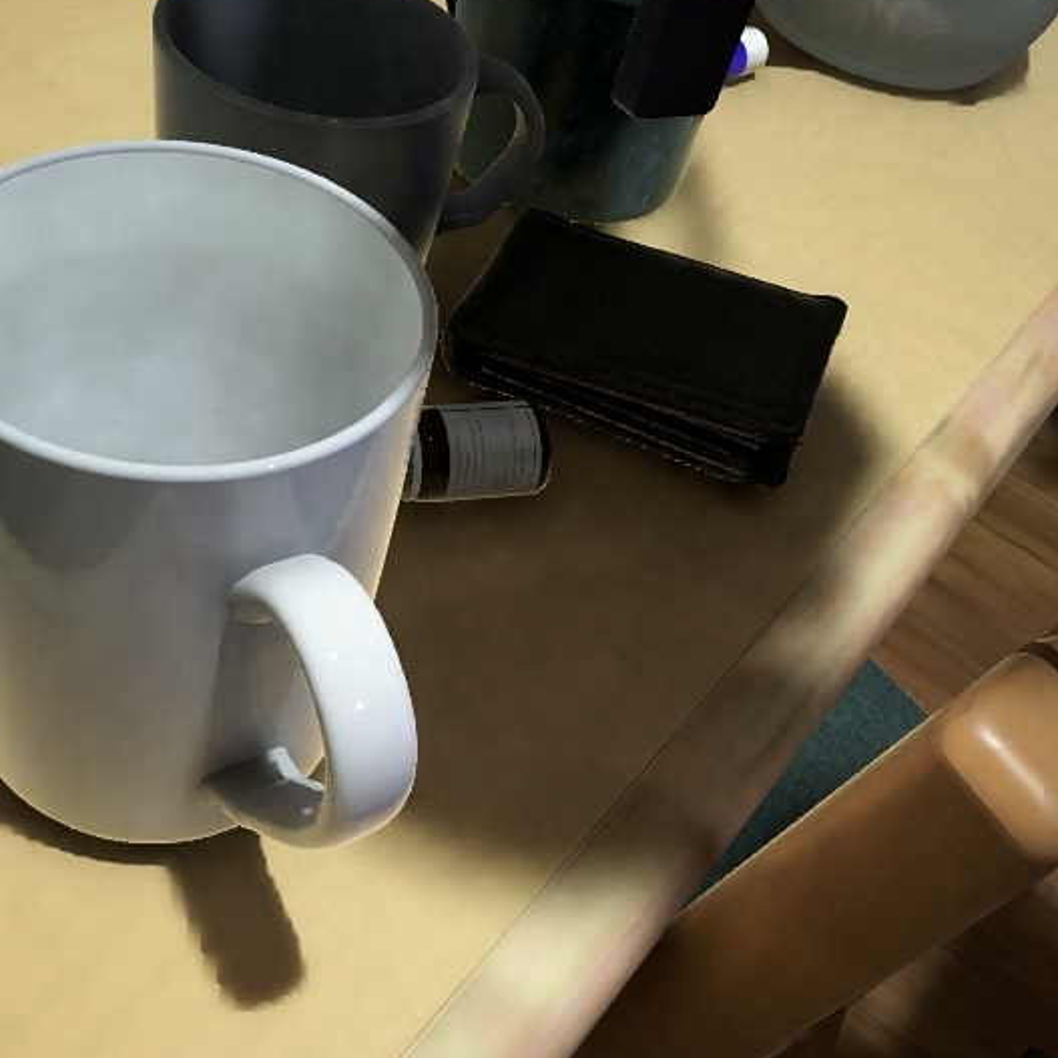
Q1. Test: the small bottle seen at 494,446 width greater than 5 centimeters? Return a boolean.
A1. False

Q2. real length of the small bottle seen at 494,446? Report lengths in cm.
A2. Approx. 3.6 centimeters

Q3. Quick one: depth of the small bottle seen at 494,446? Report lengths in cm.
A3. Approx. 35.9 centimeters

